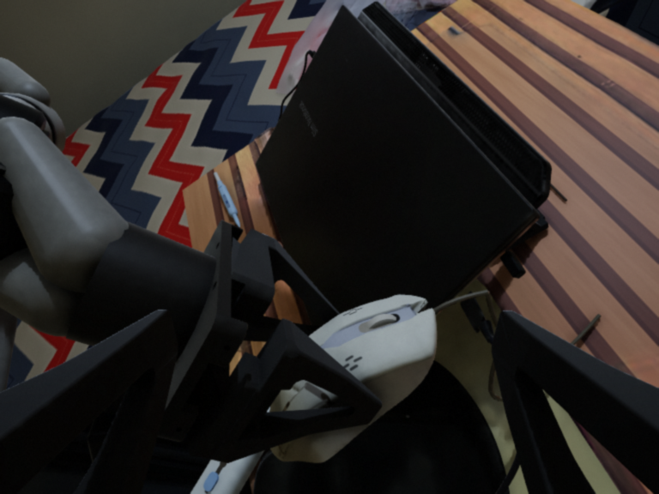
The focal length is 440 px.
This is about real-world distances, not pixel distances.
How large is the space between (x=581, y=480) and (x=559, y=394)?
0.022 metres

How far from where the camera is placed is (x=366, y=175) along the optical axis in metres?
0.395

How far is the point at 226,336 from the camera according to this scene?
164 millimetres

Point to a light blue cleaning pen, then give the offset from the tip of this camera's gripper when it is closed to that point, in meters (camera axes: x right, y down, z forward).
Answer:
(228, 206), offset (-0.139, -0.077, 0.483)

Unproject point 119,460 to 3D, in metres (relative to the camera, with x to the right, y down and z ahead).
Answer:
(-0.045, 0.045, 0.093)

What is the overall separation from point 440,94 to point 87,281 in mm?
299

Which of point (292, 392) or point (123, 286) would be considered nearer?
point (123, 286)

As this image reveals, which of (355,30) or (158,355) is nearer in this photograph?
(158,355)

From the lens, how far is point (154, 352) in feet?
0.337

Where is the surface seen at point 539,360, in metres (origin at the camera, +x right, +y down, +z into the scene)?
(0.043, 0.024, 0.091)

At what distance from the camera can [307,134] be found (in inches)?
19.39

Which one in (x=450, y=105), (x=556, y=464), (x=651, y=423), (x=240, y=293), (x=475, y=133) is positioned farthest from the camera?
(x=450, y=105)

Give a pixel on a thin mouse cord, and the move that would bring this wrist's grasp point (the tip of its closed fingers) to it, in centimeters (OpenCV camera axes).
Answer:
(495, 322), offset (9.5, 2.2, 13.7)

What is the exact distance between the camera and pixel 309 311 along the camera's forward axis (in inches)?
17.00

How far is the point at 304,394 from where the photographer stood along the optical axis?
0.229 metres

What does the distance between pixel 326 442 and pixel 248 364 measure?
3.07 inches

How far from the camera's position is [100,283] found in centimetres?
17.3

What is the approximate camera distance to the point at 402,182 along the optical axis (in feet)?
1.169

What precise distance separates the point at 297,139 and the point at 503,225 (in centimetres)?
29.8
